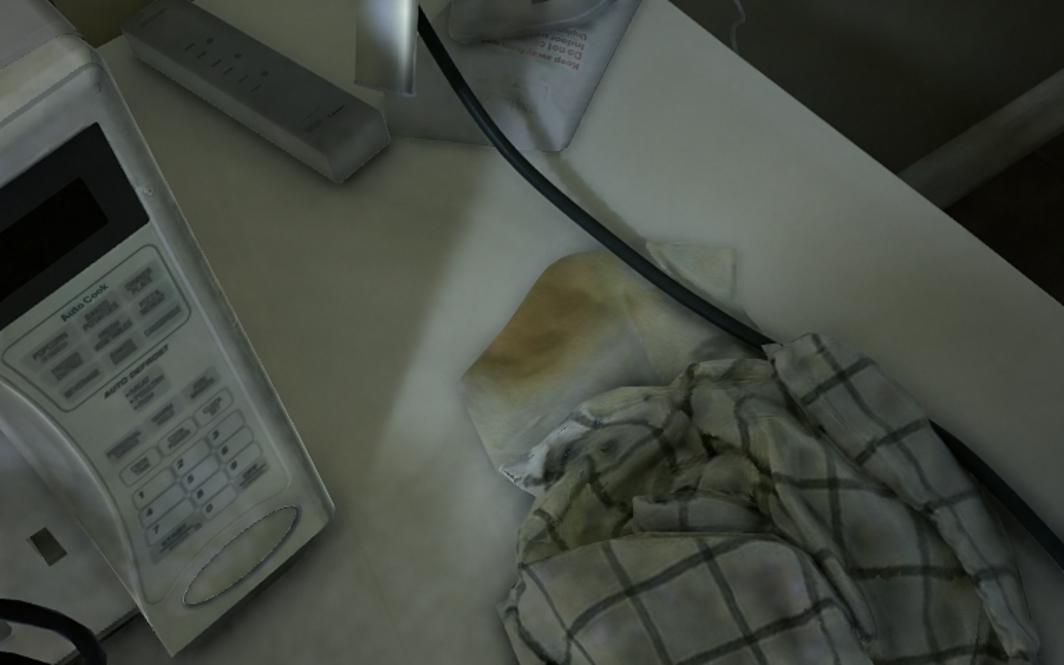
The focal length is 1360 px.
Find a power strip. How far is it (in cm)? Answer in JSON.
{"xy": [297, 128], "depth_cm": 82.3}
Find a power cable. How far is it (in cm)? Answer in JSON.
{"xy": [539, 179], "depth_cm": 75.0}
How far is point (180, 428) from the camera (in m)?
0.550
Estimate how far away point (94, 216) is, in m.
0.464
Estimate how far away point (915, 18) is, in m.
1.547
